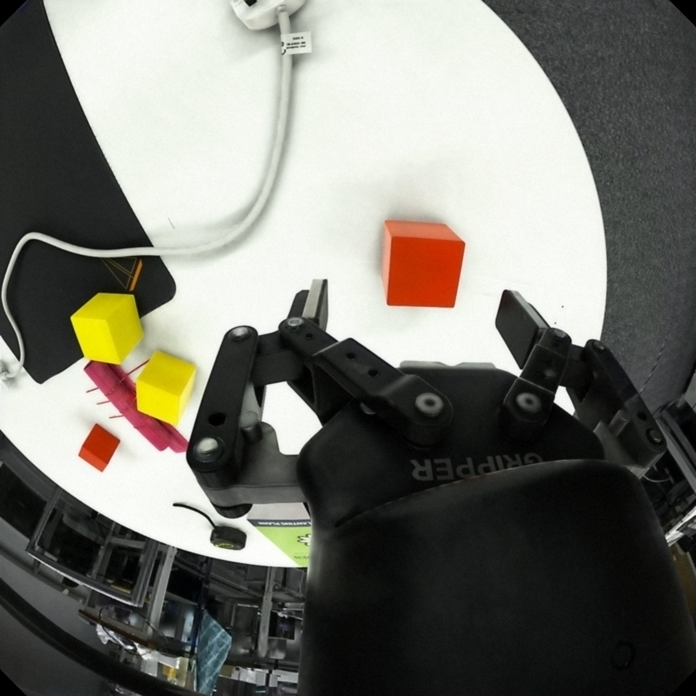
Question: To grab the surface at column 318, row 157, do I steer left or right?
A) left
B) right
Answer: A

Question: Find: distance between gripper tips and the yellow cube seen at column 100, row 318.
A) 10 inches
B) 89 inches
C) 43 inches
D) 21 inches
Answer: A

Question: What side-to-side motion aligns the claw with the surface at column 70, row 358?
A) left: 16 inches
B) right: 16 inches
Answer: A

Question: In the direction the gripper is pointing, how far off is the red cube seen at column 427, row 263?
A) 2 inches
B) 3 inches
Answer: A

